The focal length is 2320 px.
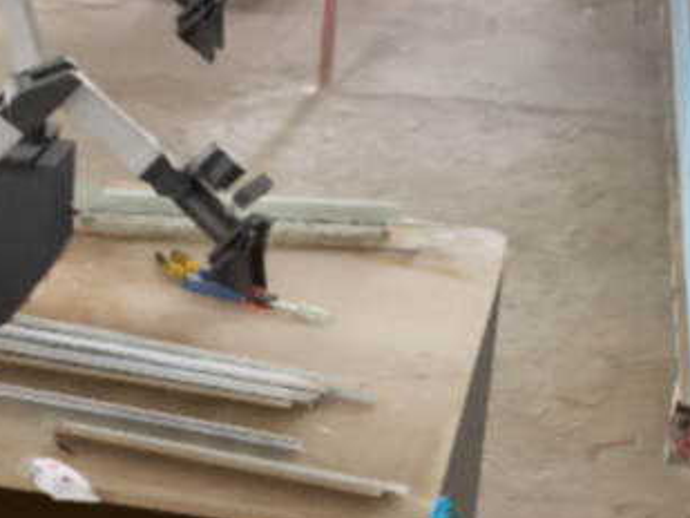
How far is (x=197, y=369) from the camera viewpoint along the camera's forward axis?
347.4 cm

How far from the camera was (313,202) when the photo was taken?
13.237ft

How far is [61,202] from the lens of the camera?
433.3cm

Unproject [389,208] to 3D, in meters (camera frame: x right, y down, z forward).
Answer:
(0.077, -0.087, 4.044)

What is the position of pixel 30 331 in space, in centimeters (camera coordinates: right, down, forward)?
(-48.3, 11.1, 355.7)

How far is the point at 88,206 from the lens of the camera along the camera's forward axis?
4.004 meters

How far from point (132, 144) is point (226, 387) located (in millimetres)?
462

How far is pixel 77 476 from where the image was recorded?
125.22 inches

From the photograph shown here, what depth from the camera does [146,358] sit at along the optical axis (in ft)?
11.463

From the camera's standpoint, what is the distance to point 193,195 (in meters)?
3.718

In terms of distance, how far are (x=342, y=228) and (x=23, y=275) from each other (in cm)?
69.2

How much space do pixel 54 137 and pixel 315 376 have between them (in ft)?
3.567

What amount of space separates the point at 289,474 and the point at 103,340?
527mm

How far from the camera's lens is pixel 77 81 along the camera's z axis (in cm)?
357.3

